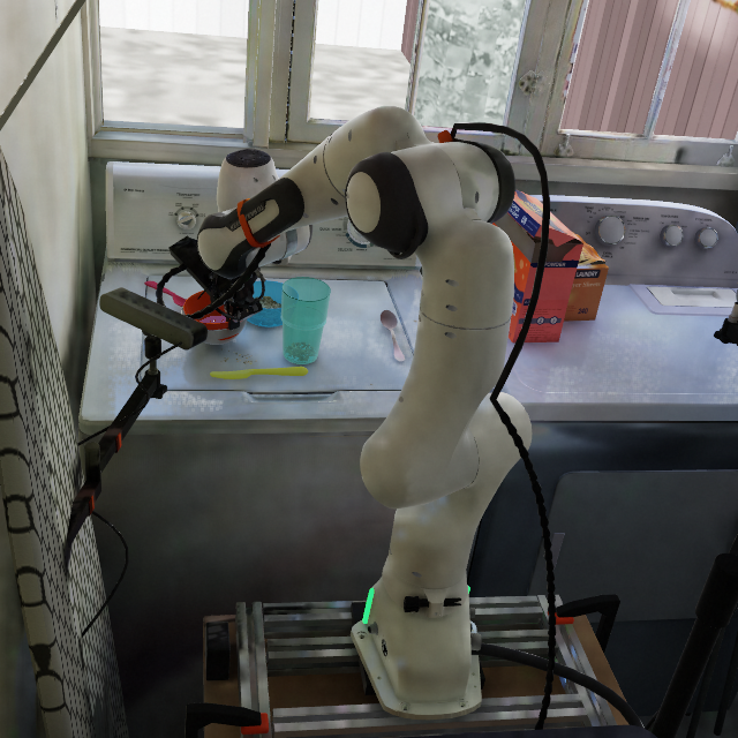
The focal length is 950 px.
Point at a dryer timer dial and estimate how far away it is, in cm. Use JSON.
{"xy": [616, 231], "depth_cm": 217.3}
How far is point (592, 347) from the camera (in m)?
1.93
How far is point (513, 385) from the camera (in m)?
1.76
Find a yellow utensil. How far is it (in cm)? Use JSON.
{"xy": [246, 374], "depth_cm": 168.2}
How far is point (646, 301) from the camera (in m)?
2.14
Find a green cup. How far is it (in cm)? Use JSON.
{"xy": [305, 326], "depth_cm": 167.5}
